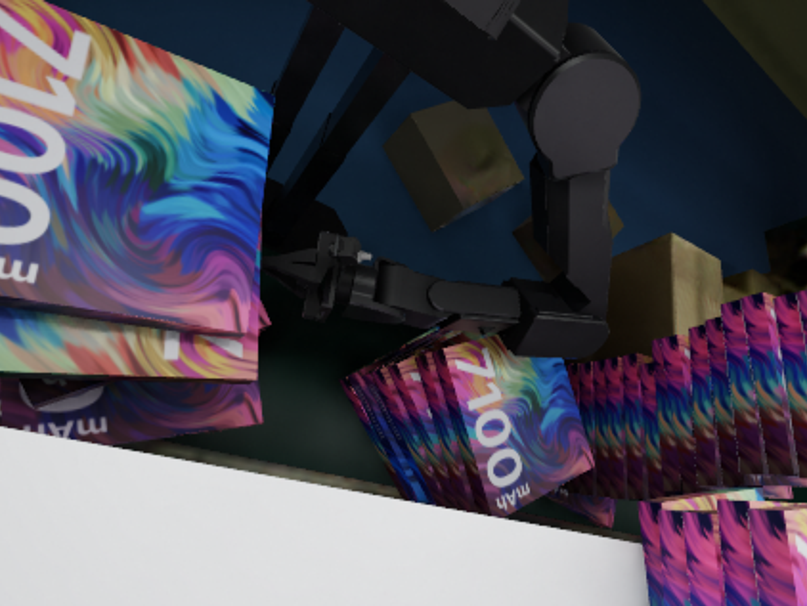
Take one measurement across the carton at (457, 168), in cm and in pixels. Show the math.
Real span ≈ 44.6 cm
Endpoints: (423, 109), (480, 207)
Apparent span = √((480 − 423)² + (207 − 109)²) = 113 px
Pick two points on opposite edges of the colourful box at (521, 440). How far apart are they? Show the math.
Real span ≈ 28.5 cm
Endpoints: (491, 336), (539, 498)
Apparent span = √((539 − 491)² + (498 − 336)²) = 169 px
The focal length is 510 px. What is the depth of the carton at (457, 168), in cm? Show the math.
Depth = focal length × real span / apparent span = 510 × 44.6 / 113 = 201.3 cm
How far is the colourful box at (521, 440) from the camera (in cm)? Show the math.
Depth = focal length × real span / apparent span = 510 × 28.5 / 169 = 86.0 cm
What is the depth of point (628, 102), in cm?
53.0
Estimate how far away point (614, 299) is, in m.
1.564
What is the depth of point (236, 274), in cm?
51.8
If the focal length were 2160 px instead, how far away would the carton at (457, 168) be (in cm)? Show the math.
Depth = focal length × real span / apparent span = 2160 × 44.6 / 113 = 852.5 cm
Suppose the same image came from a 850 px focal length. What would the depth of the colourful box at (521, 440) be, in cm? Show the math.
Depth = focal length × real span / apparent span = 850 × 28.5 / 169 = 143.3 cm
